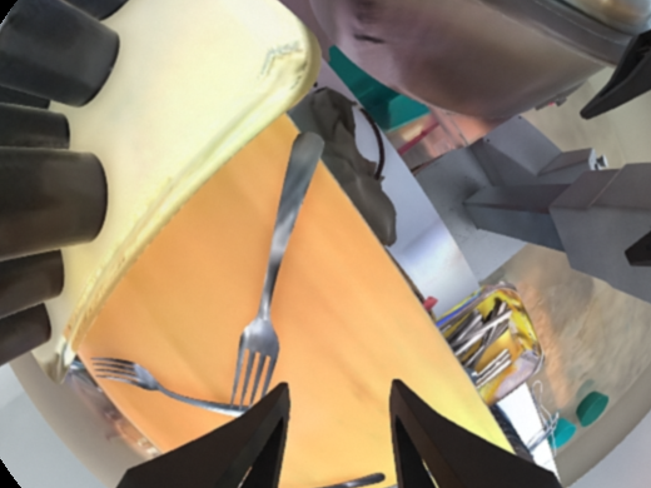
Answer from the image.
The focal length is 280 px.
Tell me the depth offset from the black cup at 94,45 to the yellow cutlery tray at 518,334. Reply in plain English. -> 0.268 m, approximately.
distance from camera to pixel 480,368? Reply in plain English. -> Pixel 480,368 sits about 0.399 m away.
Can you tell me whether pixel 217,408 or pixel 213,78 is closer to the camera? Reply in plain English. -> Pixel 213,78 is nearer the lens.
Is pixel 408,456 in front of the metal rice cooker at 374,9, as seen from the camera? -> yes
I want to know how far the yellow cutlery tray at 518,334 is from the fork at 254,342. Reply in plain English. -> That's roughly 0.440 m.
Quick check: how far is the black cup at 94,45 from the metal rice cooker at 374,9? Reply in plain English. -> My estimate is 0.221 m.
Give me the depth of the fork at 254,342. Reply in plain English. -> About 0.164 m.
